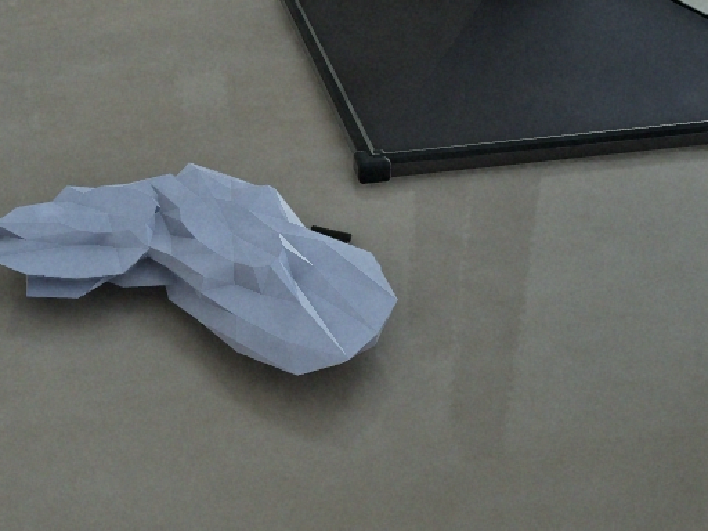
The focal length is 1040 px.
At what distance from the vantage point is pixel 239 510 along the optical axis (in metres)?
0.49

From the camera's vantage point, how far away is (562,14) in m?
0.87

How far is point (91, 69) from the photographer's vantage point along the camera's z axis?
2.935 ft

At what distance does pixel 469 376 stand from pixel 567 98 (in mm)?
315

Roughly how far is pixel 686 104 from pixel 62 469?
0.55 metres

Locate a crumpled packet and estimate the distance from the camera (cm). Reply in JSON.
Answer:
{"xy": [143, 227], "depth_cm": 62.8}

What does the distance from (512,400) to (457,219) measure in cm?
18.1

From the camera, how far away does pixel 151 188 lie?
663 mm

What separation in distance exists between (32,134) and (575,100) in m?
0.42

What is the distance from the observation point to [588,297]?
2.094 ft

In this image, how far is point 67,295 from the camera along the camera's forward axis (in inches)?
23.79

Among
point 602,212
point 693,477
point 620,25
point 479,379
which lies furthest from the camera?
point 620,25

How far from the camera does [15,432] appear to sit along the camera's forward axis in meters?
0.54

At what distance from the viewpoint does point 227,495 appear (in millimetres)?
503

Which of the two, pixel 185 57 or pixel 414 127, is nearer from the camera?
pixel 414 127

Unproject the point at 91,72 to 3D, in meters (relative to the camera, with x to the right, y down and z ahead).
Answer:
(-0.224, -0.165, 0.890)

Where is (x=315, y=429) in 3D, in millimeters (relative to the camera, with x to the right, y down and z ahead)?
(-20, 85, 541)

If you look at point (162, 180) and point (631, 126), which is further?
point (631, 126)
